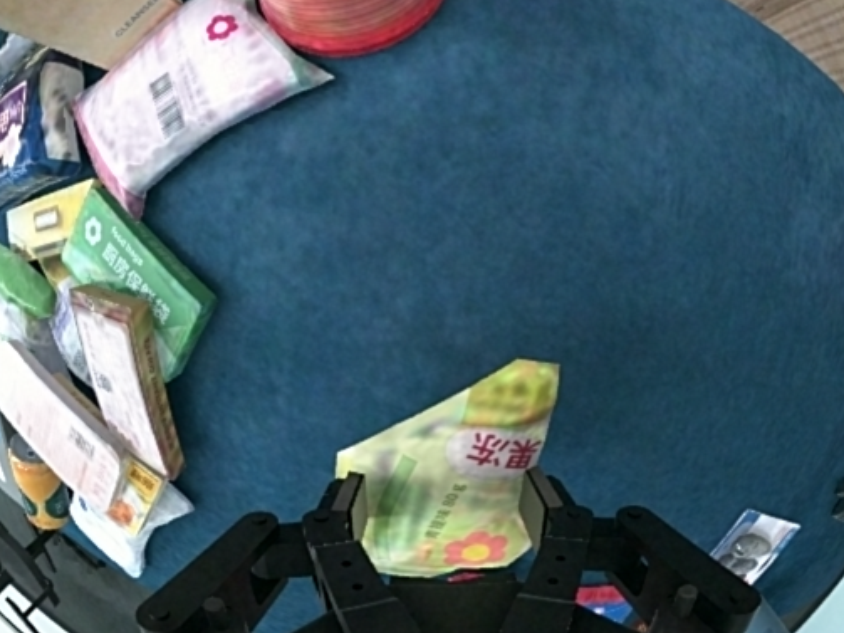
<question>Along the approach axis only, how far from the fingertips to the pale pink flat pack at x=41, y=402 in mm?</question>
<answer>37 millimetres</answer>
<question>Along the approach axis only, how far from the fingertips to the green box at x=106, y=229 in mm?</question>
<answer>54 millimetres</answer>
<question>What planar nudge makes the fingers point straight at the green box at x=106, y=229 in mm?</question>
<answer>left by 220 millimetres, up by 118 millimetres</answer>
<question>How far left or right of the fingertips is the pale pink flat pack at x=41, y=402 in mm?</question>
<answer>left by 290 millimetres</answer>
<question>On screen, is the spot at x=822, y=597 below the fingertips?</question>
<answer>yes</answer>
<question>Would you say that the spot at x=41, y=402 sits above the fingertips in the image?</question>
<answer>yes</answer>
